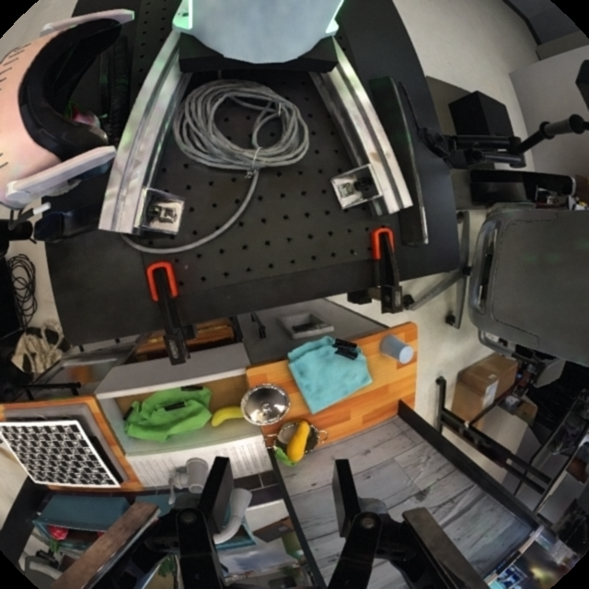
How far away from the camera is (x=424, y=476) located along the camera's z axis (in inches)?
16.04

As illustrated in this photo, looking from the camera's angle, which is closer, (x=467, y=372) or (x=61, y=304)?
(x=61, y=304)

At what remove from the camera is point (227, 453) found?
1.637 feet

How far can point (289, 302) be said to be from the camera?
32.3cm

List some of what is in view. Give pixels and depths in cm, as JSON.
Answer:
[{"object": "yellow squash", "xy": [294, 456], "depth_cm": 48.2}, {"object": "office chair", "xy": [529, 280], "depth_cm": 60.1}, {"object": "green cloth", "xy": [156, 411], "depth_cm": 49.8}]

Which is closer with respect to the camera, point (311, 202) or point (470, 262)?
point (311, 202)

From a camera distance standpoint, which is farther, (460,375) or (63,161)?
(460,375)

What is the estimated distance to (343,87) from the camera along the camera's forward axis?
24.5 cm

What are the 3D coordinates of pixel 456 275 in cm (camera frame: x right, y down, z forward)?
(77.3, -9.0, 112.6)

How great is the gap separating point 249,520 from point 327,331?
148.9 centimetres

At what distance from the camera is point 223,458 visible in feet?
0.379

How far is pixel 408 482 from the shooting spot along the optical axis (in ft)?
1.329

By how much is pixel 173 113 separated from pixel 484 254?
106.2cm

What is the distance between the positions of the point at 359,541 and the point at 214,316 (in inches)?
10.62

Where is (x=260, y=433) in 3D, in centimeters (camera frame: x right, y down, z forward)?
(-7.2, 29.5, 51.8)

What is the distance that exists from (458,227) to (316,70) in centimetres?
140.7

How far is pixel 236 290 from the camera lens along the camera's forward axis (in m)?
0.303

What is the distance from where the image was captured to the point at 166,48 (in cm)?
18.3
